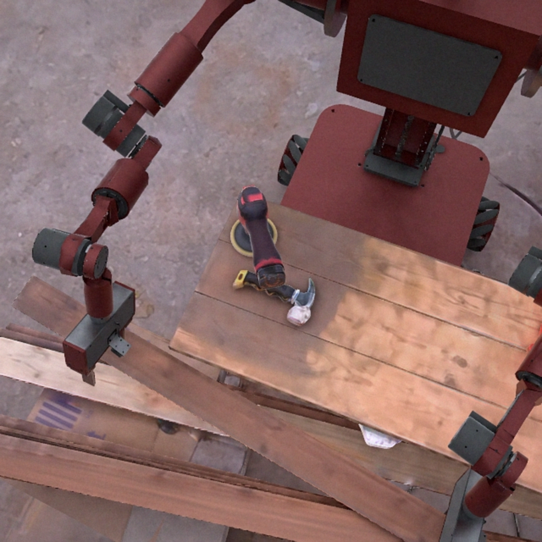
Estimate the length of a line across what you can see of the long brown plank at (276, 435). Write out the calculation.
True size ~ 7.6 cm
Opposite edges: (265, 457), (285, 421)
Size in pixels = sqrt((285 - 265)**2 + (457 - 421)**2) = 41 px
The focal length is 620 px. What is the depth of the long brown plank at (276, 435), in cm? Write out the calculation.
Depth = focal length * true size / size in pixels = 620 * 7.6 / 41 = 114.9 cm
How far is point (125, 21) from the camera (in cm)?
248.7
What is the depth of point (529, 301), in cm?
125.1
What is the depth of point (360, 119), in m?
1.91
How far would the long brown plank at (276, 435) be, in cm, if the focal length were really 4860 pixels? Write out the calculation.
Depth = focal length * true size / size in pixels = 4860 * 7.6 / 41 = 900.9 cm
